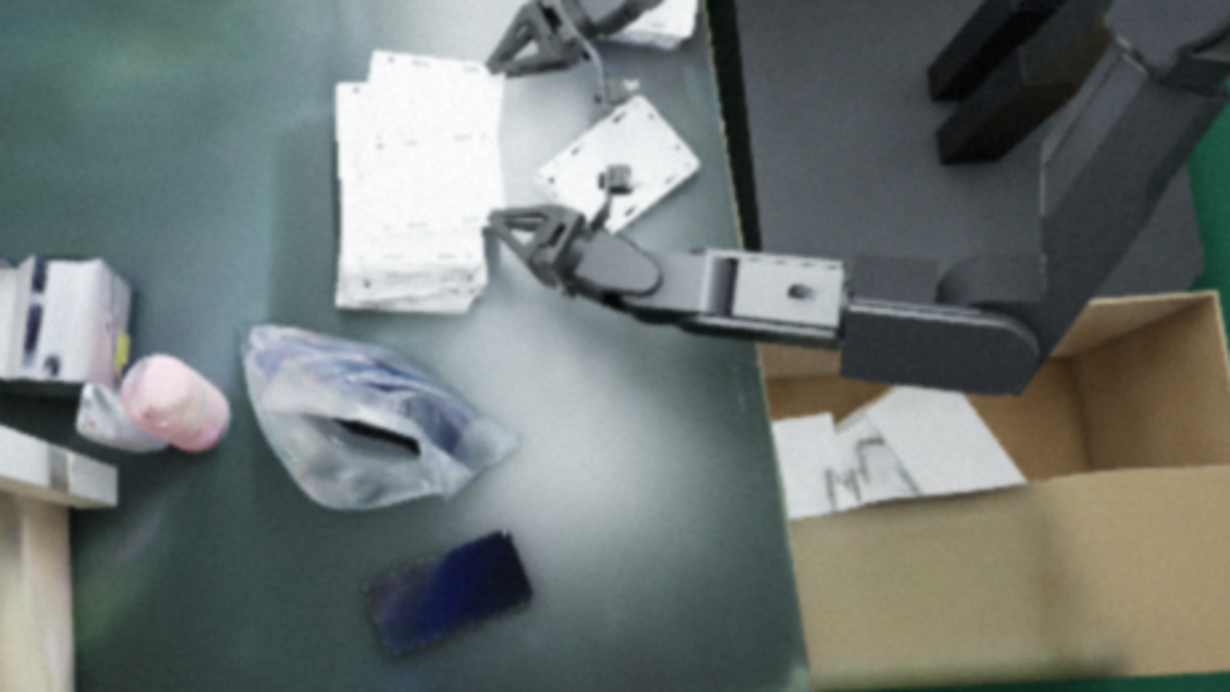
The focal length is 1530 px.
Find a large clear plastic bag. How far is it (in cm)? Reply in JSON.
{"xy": [347, 405], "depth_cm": 143.4}
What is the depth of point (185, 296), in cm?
166.9
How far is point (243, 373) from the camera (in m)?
1.65
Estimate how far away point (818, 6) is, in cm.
223.3
